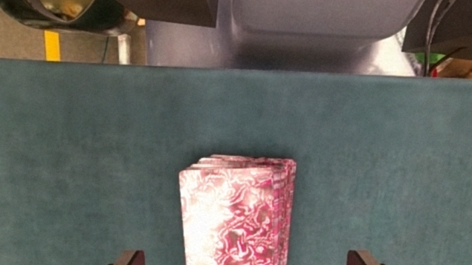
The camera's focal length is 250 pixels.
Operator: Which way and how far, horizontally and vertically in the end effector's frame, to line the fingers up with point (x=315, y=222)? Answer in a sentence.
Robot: Move the gripper 53 millimeters right and 19 millimeters down.
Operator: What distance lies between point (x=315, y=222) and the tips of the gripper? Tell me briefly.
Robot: Around 88 millimeters to point (x=315, y=222).
